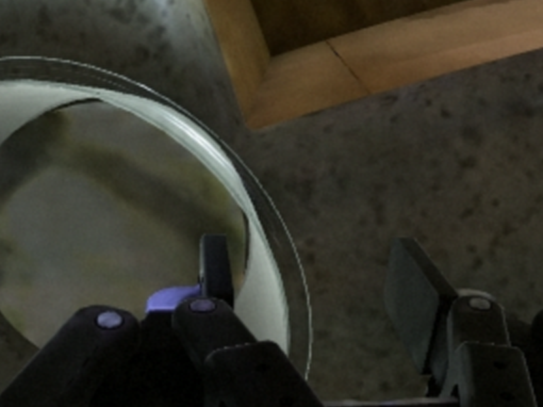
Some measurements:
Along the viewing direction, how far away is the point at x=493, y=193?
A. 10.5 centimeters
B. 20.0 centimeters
B

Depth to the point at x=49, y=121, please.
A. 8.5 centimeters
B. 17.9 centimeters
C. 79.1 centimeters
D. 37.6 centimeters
B

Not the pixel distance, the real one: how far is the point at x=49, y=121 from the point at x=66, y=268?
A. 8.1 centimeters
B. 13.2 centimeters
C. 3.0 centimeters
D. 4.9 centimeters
D

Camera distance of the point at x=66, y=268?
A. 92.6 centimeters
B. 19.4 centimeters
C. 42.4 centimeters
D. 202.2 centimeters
B

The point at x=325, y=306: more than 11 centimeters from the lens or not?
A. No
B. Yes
B

